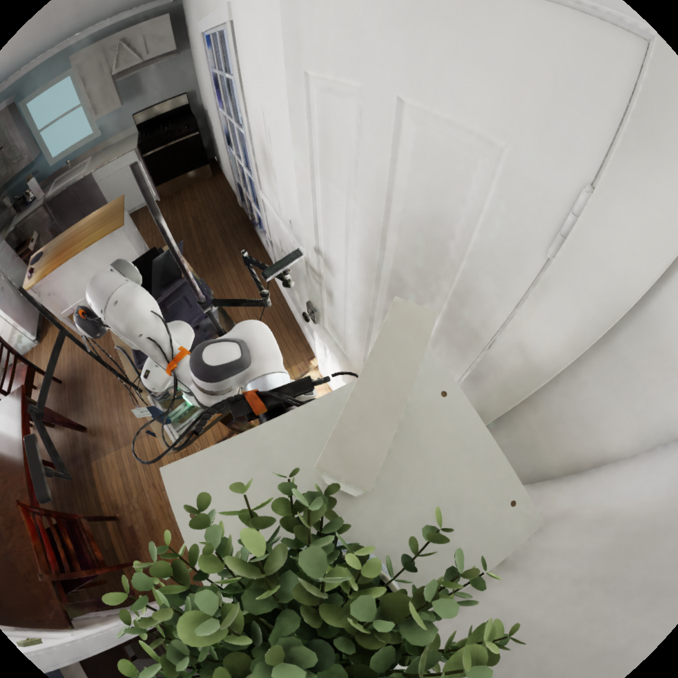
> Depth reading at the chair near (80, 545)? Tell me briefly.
Roughly 105.7 cm.
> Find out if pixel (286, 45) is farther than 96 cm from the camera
nope
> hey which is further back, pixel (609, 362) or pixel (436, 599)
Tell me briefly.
Pixel (609, 362), it's more distant.
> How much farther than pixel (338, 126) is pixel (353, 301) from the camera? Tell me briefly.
Approximately 42.6 cm.
